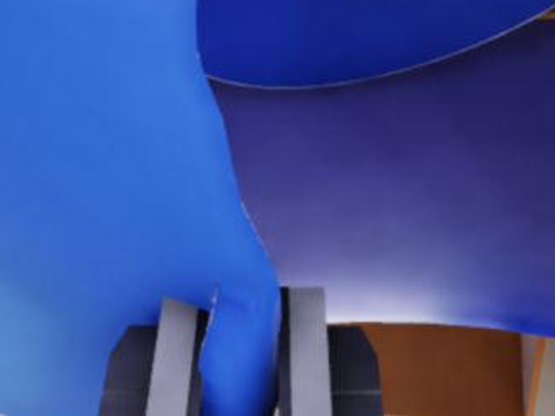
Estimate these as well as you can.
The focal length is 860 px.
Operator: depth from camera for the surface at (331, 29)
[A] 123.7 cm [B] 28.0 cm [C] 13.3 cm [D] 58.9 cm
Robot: [D]
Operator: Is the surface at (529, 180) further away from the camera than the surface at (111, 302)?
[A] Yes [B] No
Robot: [A]
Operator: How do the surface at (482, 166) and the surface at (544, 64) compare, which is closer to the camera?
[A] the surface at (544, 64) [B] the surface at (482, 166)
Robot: [B]
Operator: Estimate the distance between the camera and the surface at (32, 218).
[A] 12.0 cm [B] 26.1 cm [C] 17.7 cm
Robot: [A]
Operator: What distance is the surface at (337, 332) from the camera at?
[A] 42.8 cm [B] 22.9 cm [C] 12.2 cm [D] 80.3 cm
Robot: [C]
